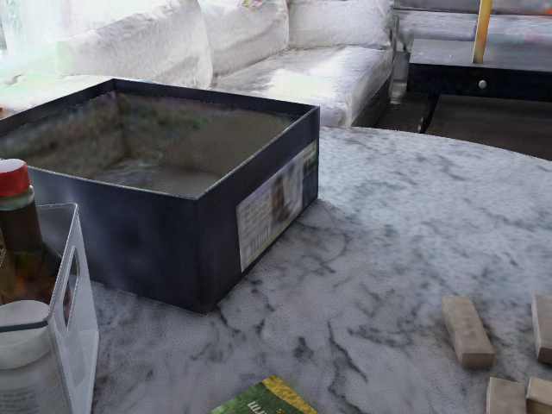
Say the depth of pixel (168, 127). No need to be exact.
about 31 inches

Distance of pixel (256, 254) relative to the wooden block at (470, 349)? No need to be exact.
about 9 inches

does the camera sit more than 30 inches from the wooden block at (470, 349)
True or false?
false

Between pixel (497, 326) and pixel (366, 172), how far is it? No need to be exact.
about 13 inches

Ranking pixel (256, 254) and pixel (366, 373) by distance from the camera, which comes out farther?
pixel (256, 254)

